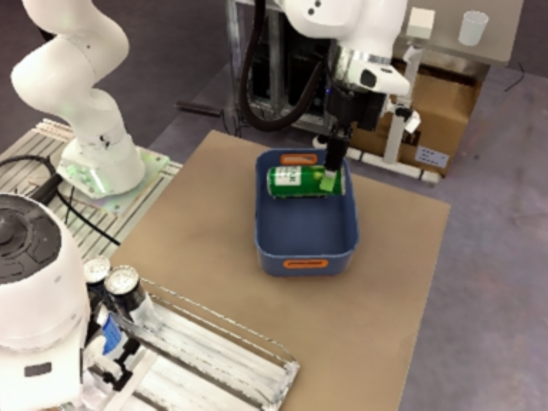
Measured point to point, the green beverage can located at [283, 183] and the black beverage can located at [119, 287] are 315 mm apart.
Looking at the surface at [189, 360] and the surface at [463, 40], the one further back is the surface at [463, 40].
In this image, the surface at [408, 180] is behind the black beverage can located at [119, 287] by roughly 1533 mm.
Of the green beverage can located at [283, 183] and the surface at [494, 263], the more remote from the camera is the surface at [494, 263].
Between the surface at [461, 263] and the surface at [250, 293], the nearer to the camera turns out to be the surface at [250, 293].
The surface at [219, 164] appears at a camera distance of 1107 mm.
